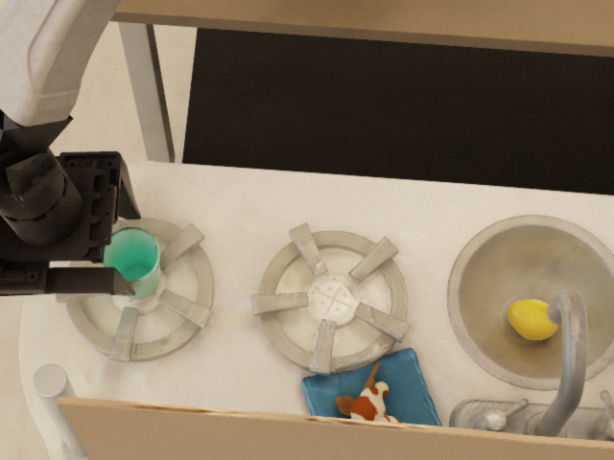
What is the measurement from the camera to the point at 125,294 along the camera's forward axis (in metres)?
1.140

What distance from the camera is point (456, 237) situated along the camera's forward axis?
1.244m

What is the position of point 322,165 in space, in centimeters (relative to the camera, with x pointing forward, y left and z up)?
(180.9, -2.1, 8.4)

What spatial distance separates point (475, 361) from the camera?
1.202 metres

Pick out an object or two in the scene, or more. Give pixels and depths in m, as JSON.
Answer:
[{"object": "tap handle", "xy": [497, 425], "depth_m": 1.123}, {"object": "spout", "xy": [576, 323], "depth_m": 1.043}]

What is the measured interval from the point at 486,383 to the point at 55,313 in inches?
14.96

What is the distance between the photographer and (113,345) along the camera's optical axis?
117.7 cm

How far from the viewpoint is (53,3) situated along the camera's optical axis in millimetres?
849

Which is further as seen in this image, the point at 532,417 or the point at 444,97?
the point at 444,97

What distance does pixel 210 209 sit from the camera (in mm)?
1249

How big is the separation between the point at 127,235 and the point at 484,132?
0.784 metres

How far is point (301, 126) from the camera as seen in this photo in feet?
5.999

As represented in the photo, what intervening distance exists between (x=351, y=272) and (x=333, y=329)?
54 mm

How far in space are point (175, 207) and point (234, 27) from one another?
0.170 m

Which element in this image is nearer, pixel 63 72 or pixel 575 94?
pixel 63 72

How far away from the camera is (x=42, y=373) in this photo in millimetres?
981

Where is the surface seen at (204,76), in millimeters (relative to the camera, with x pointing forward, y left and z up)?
(1853, 136, 206)
